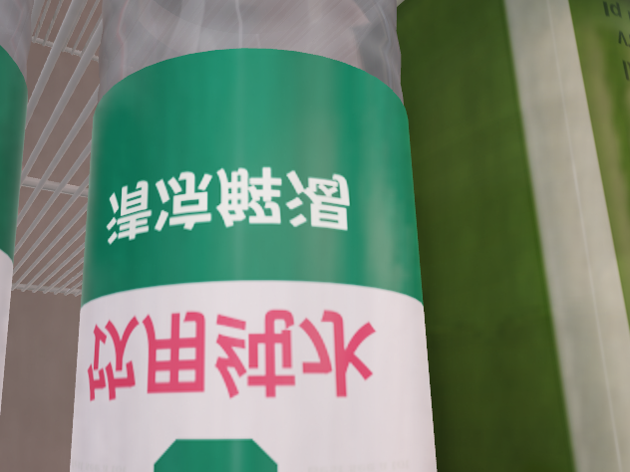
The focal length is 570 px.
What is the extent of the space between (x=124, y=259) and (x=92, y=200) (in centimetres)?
1.8

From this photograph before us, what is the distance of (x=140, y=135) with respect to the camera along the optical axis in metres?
0.087

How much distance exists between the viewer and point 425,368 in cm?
9.3

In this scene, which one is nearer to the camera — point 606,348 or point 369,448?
point 369,448

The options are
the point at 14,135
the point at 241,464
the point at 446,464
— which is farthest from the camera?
the point at 446,464

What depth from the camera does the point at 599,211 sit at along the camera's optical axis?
0.369 feet

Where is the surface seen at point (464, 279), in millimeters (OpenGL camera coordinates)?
(32, -10, -127)

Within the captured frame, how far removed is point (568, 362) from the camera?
10.7 cm

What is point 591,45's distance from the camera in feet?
0.405

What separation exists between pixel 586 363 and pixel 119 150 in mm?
90

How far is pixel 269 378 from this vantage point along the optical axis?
0.073 meters

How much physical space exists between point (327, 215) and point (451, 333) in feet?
0.193

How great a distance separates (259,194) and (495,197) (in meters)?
0.063

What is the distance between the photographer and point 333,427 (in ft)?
0.242

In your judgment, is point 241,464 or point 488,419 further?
point 488,419

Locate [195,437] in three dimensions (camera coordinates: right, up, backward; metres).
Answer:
(-0.015, -0.026, -0.071)

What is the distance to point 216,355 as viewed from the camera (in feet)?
0.241
